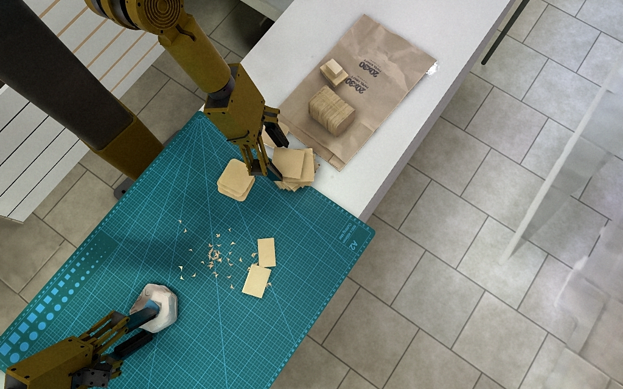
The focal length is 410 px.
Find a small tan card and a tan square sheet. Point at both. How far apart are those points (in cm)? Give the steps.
Small tan card: at (255, 279), depth ≈ 77.0 cm
Tan square sheet: at (291, 160), depth ≈ 78.4 cm
Gap in the image plane ≈ 23.4 cm
Depth gap = 78.4 − 77.0 = 1.4 cm
Straight-line distance = √(gap in the image plane² + depth gap²) = √(23.4² + 1.4²) = 23.4 cm
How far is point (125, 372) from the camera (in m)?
0.730
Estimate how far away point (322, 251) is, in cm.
78.6
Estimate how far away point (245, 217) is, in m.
0.805
